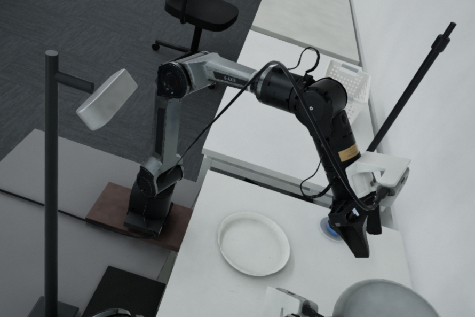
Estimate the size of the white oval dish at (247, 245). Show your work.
Physical size: about 18.3 cm
Edges: (227, 217), (279, 270)
Apparent size = sqrt((279 - 227)^2 + (270 - 217)^2) = 74 px
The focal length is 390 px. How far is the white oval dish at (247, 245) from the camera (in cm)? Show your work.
Depth = focal length * physical size / apparent size = 390 * 18.3 / 74 = 96.4 cm
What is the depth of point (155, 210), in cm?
91.6
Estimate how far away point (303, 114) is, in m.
0.550
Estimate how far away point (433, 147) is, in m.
1.138
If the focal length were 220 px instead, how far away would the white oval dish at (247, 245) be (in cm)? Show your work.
Depth = focal length * physical size / apparent size = 220 * 18.3 / 74 = 54.4 cm
